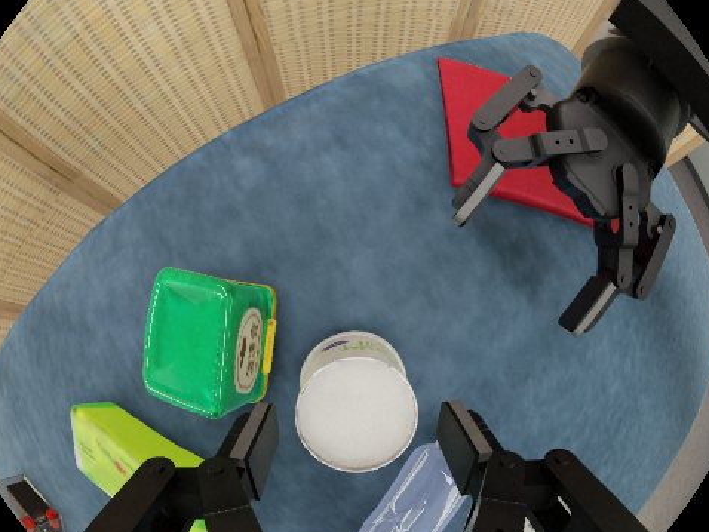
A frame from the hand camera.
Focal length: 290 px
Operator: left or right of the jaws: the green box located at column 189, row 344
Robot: left
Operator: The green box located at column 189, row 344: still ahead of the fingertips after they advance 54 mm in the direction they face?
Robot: no
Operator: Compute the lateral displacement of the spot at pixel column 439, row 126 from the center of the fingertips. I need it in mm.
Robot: right by 88 mm
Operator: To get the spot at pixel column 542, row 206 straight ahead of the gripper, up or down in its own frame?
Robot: up
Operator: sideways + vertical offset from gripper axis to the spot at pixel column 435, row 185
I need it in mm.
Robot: right by 73 mm, then up by 121 mm
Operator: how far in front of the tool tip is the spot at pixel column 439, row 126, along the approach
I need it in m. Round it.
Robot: 0.17 m
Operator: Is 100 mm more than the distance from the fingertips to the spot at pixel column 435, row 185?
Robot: no
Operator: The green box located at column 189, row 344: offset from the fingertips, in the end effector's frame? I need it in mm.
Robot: left by 93 mm, then up by 18 mm, then forward by 33 mm
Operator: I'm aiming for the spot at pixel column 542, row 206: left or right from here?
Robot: right
